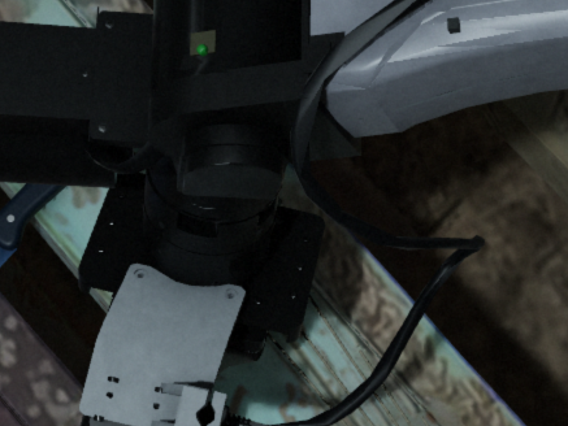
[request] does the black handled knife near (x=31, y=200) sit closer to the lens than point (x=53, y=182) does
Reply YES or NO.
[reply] NO
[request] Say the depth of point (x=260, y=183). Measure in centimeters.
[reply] 38.8 cm
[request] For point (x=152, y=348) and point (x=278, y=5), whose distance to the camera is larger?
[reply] point (x=152, y=348)
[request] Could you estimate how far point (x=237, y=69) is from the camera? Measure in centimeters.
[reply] 36.2 cm
